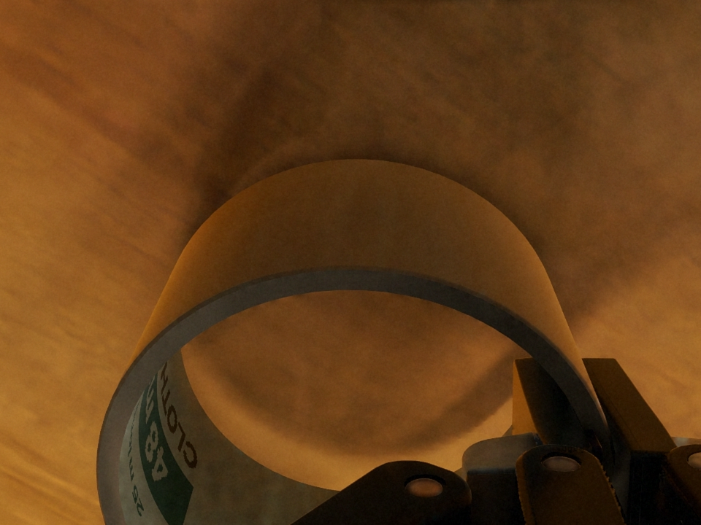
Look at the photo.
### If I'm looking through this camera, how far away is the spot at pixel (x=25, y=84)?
About 18.0 cm from the camera.

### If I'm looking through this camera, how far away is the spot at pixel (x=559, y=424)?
About 14.0 cm from the camera.

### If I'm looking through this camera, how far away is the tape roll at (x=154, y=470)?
About 15.9 cm from the camera.

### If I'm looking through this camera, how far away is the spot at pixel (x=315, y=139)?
About 18.4 cm from the camera.

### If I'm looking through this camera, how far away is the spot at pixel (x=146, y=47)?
About 17.7 cm from the camera.

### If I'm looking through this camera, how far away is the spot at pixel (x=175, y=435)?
About 17.3 cm from the camera.

